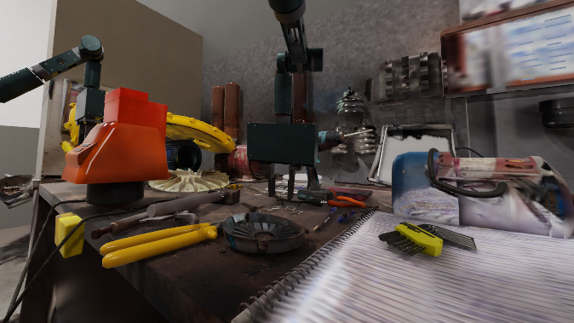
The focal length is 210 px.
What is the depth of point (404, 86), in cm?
63.9
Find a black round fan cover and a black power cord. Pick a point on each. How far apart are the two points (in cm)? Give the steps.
Black round fan cover: at (284, 241), depth ≈ 24.4 cm
Black power cord: at (60, 245), depth ≈ 32.5 cm
Gap across the image ≈ 34.6 cm
Depth gap = 32.5 - 24.4 = 8.1 cm
Total distance = √(gap across the image² + depth gap²) = √(34.6² + 8.1²) = 35.5 cm
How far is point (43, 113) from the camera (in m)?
0.849
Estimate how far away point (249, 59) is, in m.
1.127
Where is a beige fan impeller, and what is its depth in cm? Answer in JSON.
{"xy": [200, 183], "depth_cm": 69.5}
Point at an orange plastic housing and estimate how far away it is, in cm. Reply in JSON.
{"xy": [124, 172], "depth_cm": 41.2}
